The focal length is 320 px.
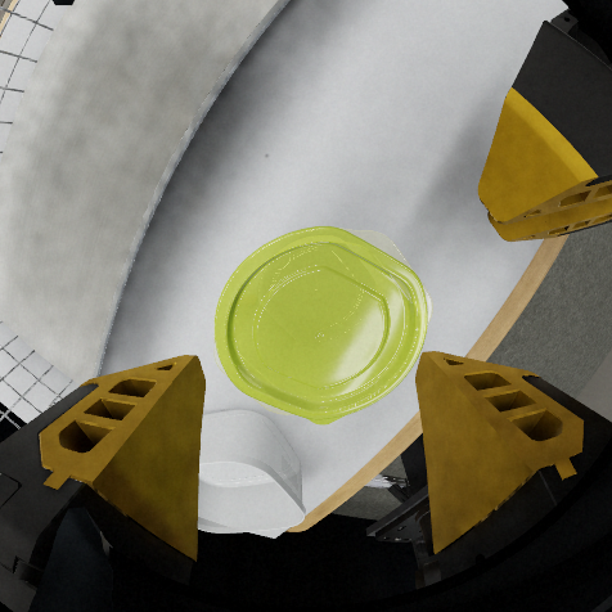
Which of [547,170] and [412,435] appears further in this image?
[412,435]

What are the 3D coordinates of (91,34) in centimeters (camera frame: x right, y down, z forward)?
(-14.3, -16.8, 11.4)

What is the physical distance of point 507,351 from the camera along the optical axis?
39.49 inches

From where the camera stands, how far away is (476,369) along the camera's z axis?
7.7cm

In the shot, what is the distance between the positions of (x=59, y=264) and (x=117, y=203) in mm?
73

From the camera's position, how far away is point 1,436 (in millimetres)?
642

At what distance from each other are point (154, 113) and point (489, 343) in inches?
12.35

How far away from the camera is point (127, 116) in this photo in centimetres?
14.2

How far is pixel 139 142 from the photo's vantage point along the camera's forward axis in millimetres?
149

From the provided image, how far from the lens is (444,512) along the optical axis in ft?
0.223

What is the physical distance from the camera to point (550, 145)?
0.057 meters

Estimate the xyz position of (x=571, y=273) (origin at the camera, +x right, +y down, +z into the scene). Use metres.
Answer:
(0.979, -0.091, 0.873)

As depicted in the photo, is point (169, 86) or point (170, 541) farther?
point (169, 86)

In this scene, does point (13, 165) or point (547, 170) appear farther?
point (13, 165)

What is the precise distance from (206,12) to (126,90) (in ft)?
0.217

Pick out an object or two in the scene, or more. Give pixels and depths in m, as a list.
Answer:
- translucent tub (394, 252): 0.135 m

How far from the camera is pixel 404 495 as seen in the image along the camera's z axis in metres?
1.209
